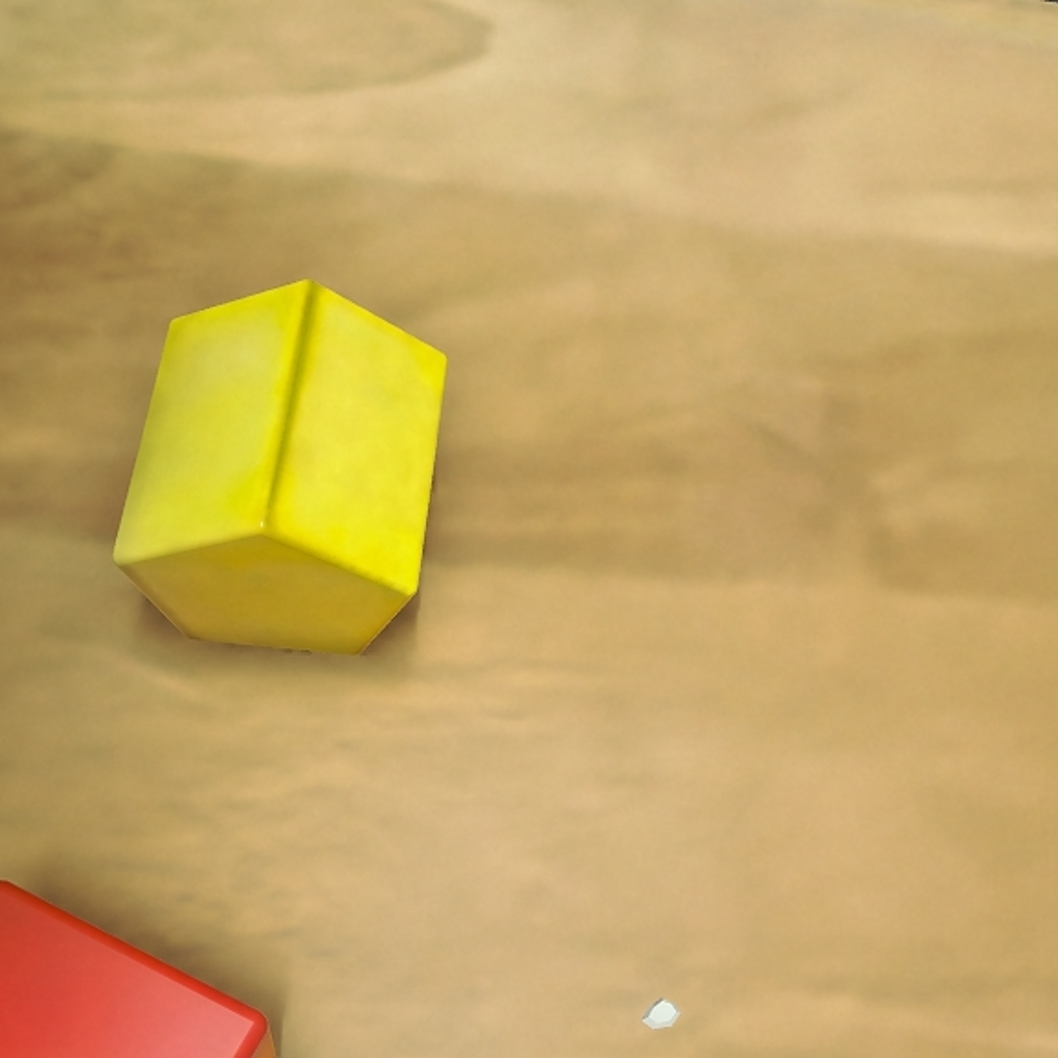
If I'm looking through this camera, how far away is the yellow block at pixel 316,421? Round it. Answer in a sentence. The distance from the camera to the yellow block at pixel 316,421 is 0.21 metres.
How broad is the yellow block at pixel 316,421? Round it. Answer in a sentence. The true width of the yellow block at pixel 316,421 is 0.04 metres.
